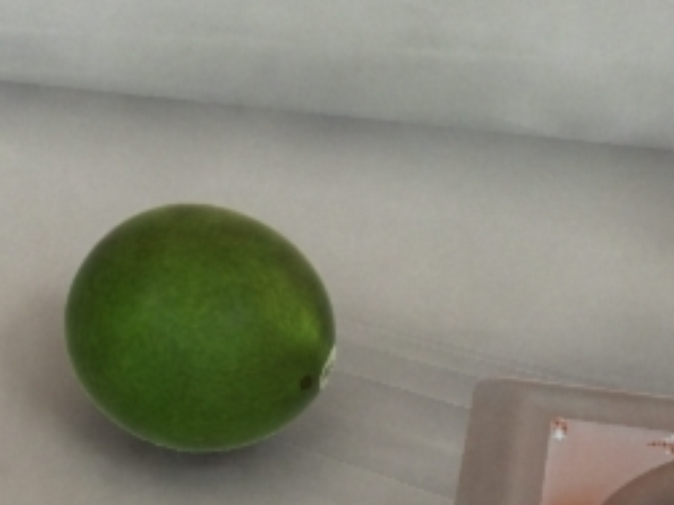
the green lime grasp width:
6.1 cm
